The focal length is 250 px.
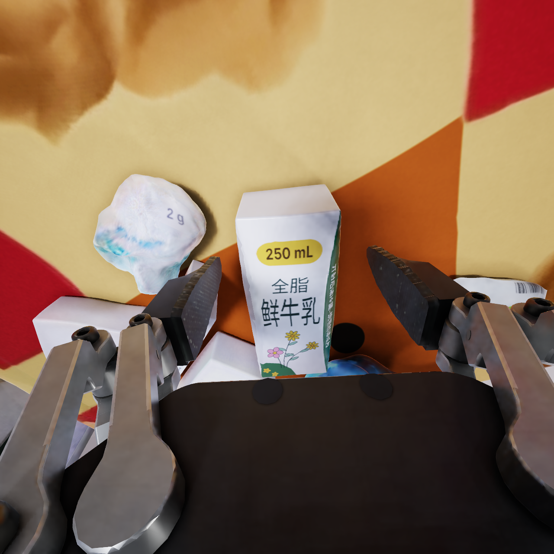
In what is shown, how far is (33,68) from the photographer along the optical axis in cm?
11.2

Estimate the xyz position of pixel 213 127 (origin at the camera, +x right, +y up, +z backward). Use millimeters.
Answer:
(-32, 77, -126)

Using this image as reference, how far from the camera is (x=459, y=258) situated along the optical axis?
17.2 cm

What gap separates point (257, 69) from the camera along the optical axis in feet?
0.373

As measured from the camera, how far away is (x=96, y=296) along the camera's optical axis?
185 millimetres

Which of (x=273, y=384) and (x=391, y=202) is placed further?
(x=391, y=202)

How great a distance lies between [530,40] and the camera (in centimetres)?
11.0

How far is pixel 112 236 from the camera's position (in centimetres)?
13.2

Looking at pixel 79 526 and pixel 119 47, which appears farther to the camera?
pixel 119 47

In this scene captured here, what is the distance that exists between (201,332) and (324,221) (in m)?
0.072

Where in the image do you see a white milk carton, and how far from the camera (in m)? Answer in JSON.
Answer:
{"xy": [283, 278], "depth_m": 0.130}

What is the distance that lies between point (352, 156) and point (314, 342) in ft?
0.367

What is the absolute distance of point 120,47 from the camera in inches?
4.29

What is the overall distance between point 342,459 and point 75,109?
176 mm

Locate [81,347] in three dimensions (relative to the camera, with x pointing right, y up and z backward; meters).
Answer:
(-0.042, -0.015, -0.053)

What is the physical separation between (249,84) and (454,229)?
14.8 cm

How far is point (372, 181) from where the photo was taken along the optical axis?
0.142m

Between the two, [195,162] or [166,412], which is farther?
[195,162]
